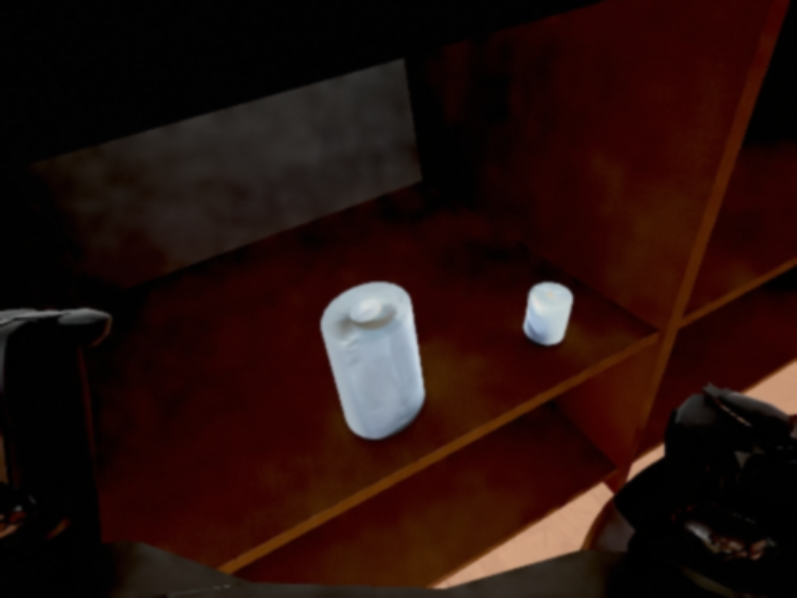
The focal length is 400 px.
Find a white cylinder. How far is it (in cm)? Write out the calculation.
Position in the image: (540, 323)
Edges: (543, 343), (552, 283)
Span in pixels = √((552 − 543)² + (343 − 283)²) = 61 px
Physical span ≈ 9.2 cm
Depth = focal length × physical span / span in pixels = 400 × 9.2 / 61 = 60.3 cm
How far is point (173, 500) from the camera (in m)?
0.516
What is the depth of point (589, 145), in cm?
57.2
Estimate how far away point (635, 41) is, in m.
0.456
